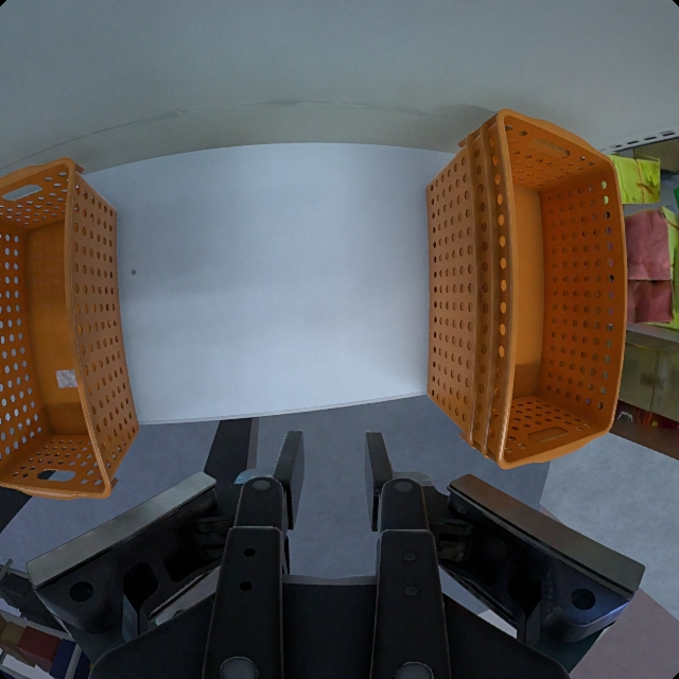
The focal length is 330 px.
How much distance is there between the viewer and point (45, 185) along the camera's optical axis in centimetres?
18.0

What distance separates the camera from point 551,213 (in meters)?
0.31

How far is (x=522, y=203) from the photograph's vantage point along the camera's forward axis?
31.7cm

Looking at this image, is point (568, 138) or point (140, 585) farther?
point (568, 138)

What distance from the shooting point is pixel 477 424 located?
25.3 centimetres

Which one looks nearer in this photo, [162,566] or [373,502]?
[162,566]

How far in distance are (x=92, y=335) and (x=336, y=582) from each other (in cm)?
27.1

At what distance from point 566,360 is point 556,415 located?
0.211ft

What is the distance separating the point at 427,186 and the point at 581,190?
178 millimetres

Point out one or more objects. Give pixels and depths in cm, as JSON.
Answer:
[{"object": "orange basket", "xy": [521, 250], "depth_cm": 32.3}]

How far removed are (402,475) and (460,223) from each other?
238 millimetres

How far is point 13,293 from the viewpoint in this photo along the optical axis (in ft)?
0.76

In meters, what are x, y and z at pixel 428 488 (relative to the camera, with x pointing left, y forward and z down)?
(-0.027, 0.090, 0.045)

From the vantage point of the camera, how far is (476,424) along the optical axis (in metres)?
0.26

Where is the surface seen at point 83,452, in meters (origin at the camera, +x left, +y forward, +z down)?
(0.269, 0.256, 0.119)

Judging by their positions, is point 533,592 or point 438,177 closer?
point 533,592

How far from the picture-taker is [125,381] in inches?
11.28

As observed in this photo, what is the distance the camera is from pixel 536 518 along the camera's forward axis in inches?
2.42
